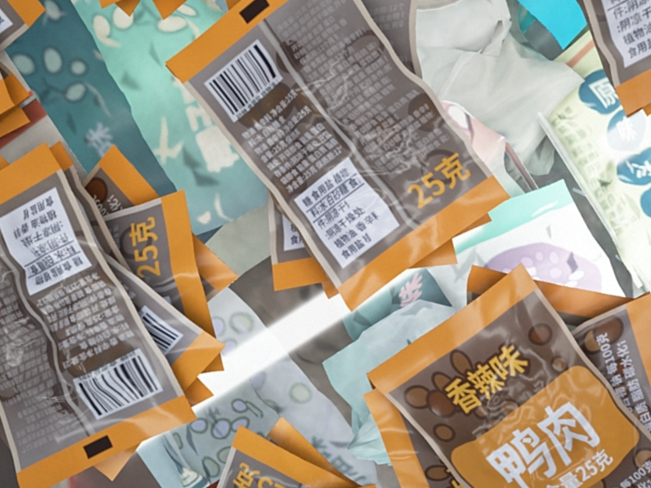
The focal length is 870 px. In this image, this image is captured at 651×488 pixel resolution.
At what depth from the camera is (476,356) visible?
12.61 inches

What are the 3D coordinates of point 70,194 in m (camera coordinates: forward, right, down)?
(0.321, -0.093, -0.018)

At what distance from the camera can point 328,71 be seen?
1.000 feet

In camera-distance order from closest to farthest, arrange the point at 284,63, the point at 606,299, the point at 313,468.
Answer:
the point at 284,63 → the point at 606,299 → the point at 313,468

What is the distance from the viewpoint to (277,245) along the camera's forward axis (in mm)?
343

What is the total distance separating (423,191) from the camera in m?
0.311

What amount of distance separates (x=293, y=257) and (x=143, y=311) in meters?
0.062

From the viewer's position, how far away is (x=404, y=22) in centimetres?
32.4

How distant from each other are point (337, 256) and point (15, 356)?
0.420 feet

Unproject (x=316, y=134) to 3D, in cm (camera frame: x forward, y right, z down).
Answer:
(31.2, -0.3, -3.9)

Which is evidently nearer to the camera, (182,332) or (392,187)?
(392,187)

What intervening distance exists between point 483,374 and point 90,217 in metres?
0.163

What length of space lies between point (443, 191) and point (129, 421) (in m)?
0.148

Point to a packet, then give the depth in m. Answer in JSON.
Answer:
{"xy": [547, 454], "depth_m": 0.323}

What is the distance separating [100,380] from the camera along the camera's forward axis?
0.323 meters

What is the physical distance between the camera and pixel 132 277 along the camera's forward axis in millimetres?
334

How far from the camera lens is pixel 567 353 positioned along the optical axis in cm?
31.3

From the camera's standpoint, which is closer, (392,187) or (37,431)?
(392,187)
